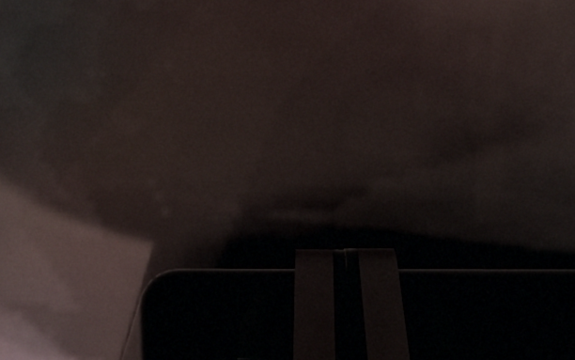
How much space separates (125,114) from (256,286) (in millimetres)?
36

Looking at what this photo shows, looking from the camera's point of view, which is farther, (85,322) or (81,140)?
(85,322)

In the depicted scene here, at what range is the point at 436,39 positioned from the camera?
0.320ft

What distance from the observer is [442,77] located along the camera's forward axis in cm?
10.4

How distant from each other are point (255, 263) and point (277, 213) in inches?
0.80

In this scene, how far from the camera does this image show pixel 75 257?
15.0 cm

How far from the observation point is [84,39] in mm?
97

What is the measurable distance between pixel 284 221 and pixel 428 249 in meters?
0.028

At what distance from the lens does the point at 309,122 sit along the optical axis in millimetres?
113

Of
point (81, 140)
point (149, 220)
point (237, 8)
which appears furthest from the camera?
point (149, 220)

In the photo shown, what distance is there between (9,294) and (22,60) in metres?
0.078

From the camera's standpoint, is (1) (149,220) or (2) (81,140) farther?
(1) (149,220)

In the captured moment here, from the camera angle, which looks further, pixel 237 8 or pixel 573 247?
pixel 573 247

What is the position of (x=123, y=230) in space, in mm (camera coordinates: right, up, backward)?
(-28, -9, -141)

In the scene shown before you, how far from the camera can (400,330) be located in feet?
0.329

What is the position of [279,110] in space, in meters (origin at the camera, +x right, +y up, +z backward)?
(-0.001, 0.009, -0.110)

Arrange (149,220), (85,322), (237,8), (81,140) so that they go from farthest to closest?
(85,322)
(149,220)
(81,140)
(237,8)

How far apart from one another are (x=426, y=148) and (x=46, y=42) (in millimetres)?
54

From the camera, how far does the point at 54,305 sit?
0.557ft

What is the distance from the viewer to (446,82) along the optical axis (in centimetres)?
10.5

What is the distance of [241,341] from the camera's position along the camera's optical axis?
10.4 cm

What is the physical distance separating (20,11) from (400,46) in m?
0.044

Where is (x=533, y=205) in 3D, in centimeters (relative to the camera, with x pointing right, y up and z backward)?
(4.0, -0.4, -13.4)
